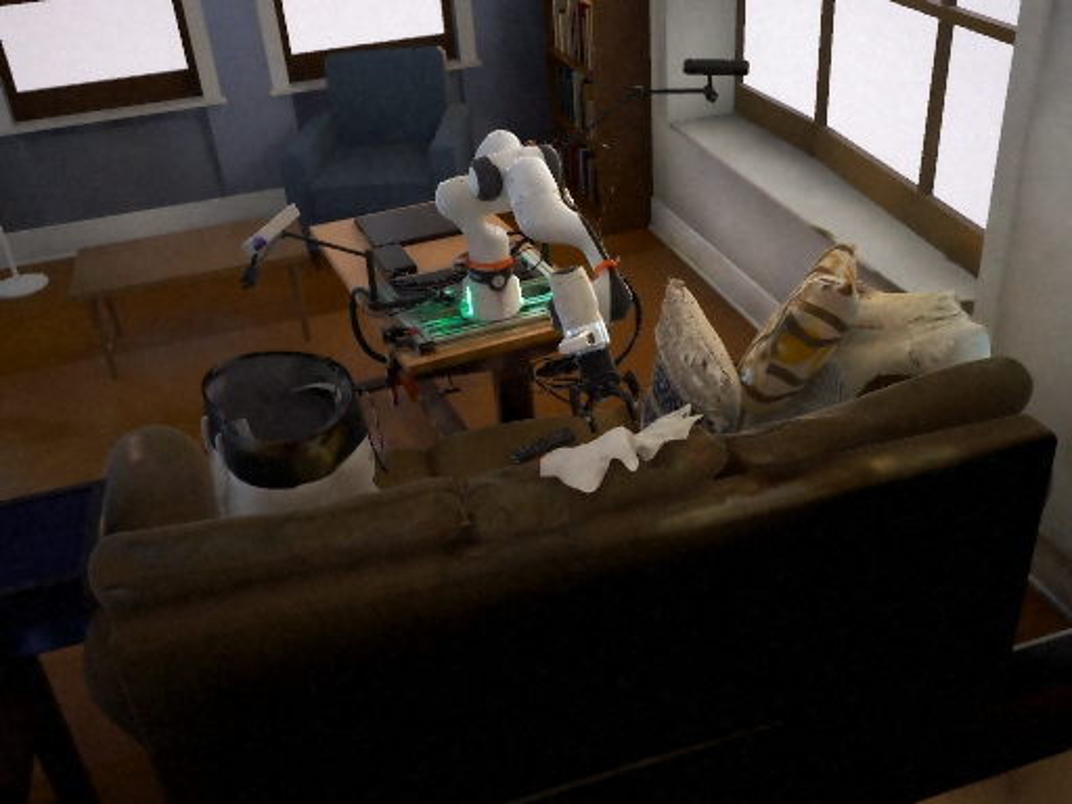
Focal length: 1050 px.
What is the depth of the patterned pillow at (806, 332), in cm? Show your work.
Physical size ~ 17.2 cm
Opposite edges: (777, 308), (831, 353)
Apparent size = sqrt((831 - 777)**2 + (353 - 308)**2) = 70 px
Distance from the camera = focal length * physical size / apparent size = 1050 * 17.2 / 70 = 258.0 cm
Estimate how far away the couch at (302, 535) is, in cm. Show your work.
Physical size ~ 67.2 cm
Opposite edges: (90, 580), (464, 501)
Apparent size = sqrt((464 - 90)**2 + (580 - 501)**2) = 382 px
Distance from the camera = focal length * physical size / apparent size = 1050 * 67.2 / 382 = 184.7 cm
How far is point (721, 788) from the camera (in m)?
2.379
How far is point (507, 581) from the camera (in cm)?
194.1
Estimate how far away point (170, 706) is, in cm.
187.8
